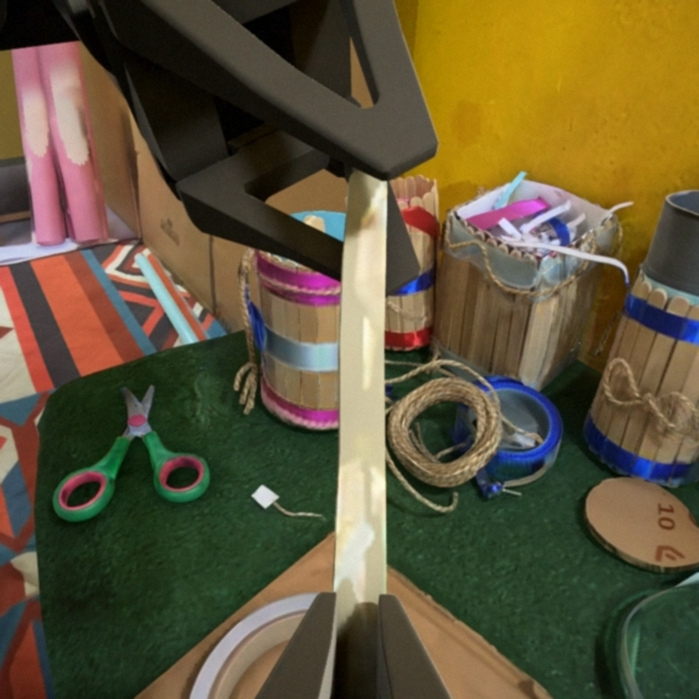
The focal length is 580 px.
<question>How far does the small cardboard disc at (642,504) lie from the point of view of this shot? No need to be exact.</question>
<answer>32 centimeters</answer>
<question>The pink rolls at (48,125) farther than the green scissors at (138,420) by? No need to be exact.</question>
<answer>81 centimeters</answer>
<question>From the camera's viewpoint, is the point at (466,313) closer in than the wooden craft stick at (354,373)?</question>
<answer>No</answer>
